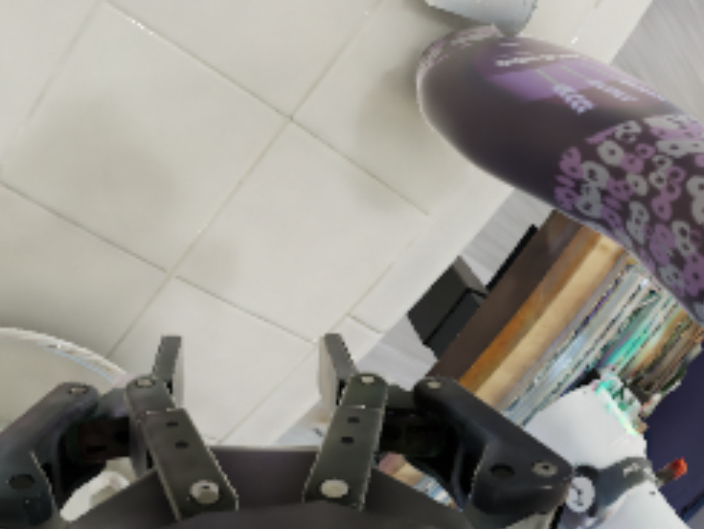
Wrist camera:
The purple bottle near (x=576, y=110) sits 7.7 inches from the camera.
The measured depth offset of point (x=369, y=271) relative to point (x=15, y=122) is 4.6 inches.
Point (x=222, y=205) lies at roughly 12.0 inches from the camera.
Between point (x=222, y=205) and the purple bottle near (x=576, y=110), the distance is 7.4 inches.
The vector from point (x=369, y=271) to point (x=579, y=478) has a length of 16.2 inches.
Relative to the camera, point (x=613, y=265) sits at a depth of 24.8 inches.
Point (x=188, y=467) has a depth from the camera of 4.5 inches.
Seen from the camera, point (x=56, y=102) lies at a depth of 9.6 inches.
